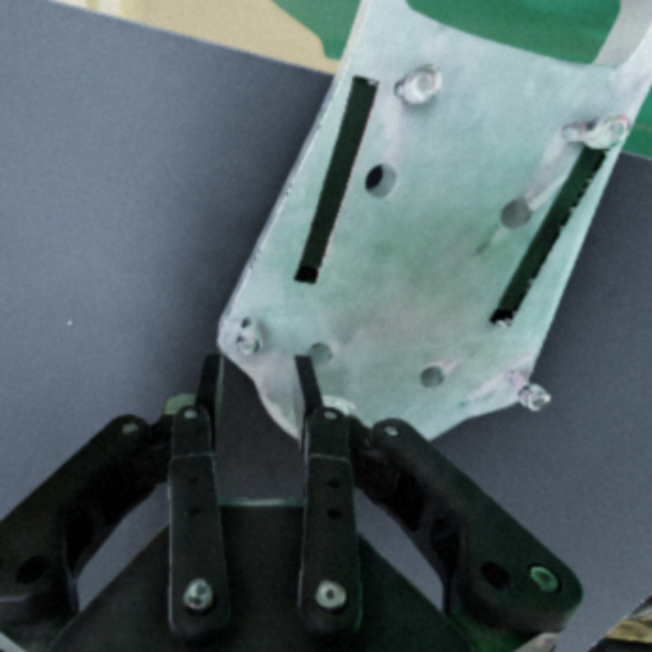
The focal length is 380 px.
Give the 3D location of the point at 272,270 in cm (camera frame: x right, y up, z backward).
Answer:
(-3.3, 3.1, -19.8)

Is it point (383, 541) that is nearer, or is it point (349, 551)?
point (349, 551)

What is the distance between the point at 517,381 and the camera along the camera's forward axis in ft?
0.824

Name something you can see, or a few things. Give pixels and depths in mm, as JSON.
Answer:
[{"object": "bolt", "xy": [586, 132], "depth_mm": 179}, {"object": "metal mounting plate", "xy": [370, 260], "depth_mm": 207}]

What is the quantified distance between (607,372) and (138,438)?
0.303 metres

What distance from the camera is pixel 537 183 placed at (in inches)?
8.07

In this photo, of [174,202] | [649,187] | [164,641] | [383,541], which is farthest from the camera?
[383,541]

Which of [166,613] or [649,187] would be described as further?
[649,187]

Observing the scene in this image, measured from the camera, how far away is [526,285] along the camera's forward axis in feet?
0.770

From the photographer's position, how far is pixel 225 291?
0.723 feet

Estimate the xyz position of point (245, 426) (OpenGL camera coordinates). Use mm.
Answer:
(-64, -70, -272)

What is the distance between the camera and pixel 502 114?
18.5 centimetres

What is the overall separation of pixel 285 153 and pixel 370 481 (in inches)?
6.10

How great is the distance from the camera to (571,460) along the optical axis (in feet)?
1.117

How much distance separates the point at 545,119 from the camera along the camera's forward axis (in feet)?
0.626

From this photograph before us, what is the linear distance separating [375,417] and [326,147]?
16.4cm

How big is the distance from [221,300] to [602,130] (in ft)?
0.616

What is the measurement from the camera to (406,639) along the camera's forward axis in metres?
0.082
